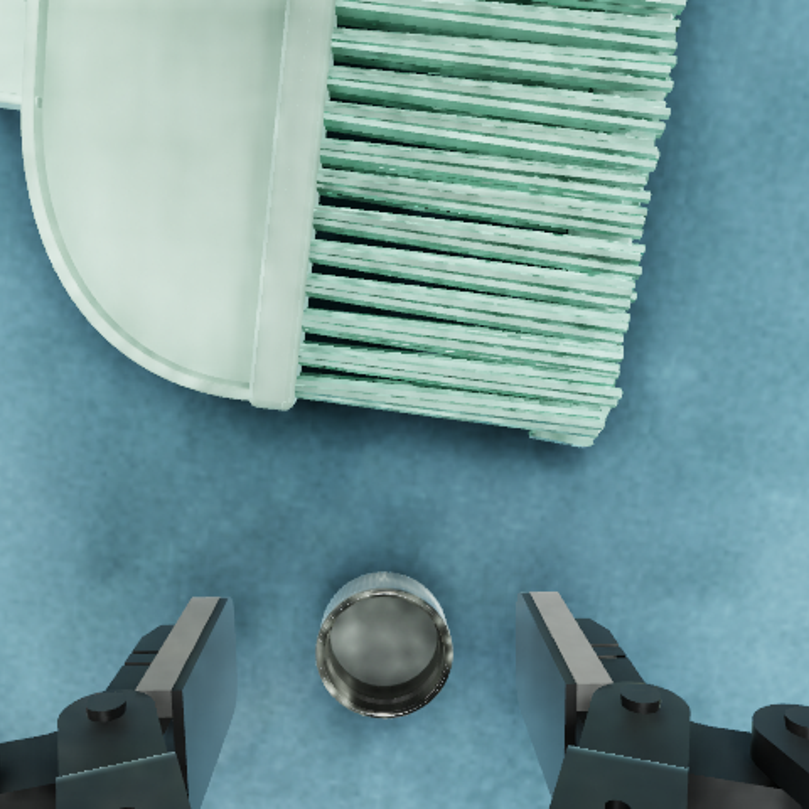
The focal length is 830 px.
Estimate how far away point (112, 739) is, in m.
0.10
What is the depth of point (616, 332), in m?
0.15
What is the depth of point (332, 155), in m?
0.14
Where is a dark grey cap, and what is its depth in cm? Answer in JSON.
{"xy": [358, 651], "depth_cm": 16.6}
